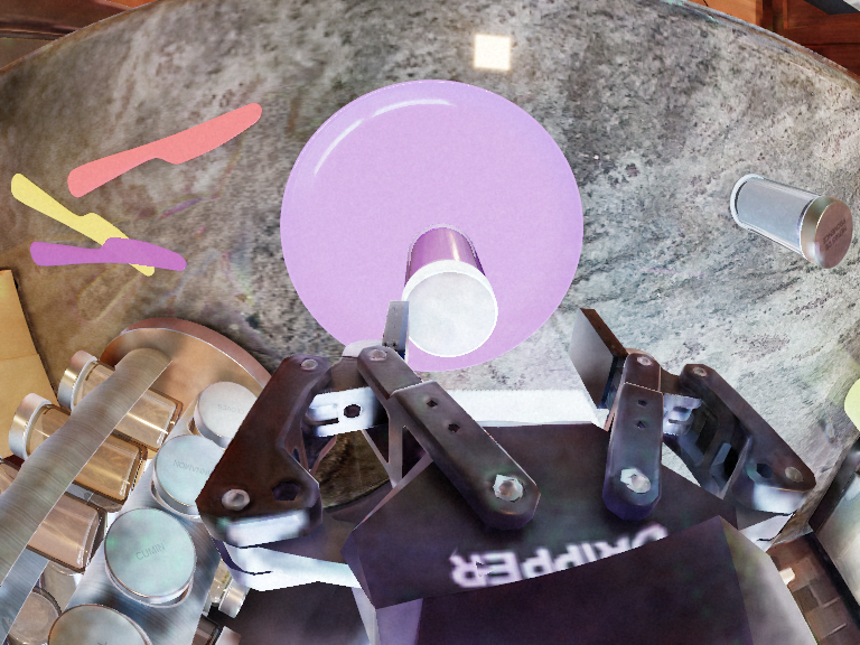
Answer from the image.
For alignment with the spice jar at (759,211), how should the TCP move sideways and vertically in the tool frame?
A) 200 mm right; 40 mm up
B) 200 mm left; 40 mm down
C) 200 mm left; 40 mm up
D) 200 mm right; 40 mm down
A

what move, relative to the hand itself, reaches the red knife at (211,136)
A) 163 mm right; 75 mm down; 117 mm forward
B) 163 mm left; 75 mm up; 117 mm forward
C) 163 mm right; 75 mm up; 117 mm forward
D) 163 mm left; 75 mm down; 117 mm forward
B

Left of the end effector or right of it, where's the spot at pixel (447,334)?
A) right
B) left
B

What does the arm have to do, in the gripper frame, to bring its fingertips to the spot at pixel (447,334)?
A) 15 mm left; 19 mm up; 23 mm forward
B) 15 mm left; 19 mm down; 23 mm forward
B

